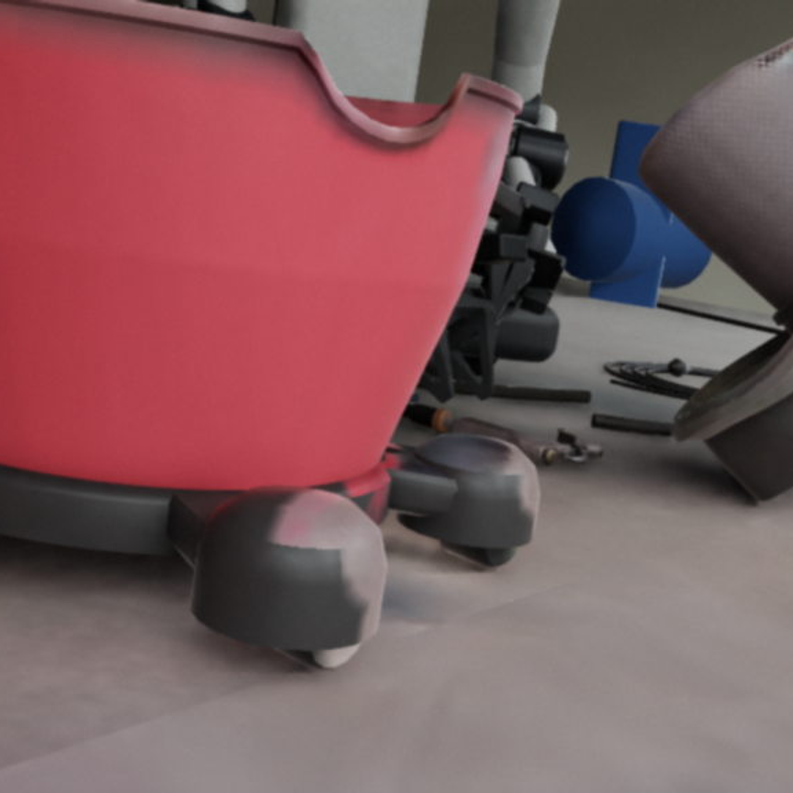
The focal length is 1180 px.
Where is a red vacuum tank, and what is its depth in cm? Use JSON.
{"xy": [87, 242], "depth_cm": 46.7}
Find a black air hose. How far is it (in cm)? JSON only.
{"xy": [545, 395], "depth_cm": 131.5}
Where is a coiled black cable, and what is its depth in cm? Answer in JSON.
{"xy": [678, 366], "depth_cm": 176.8}
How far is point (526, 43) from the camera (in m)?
1.474
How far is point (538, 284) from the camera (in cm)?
122.4
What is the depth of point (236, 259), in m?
0.480
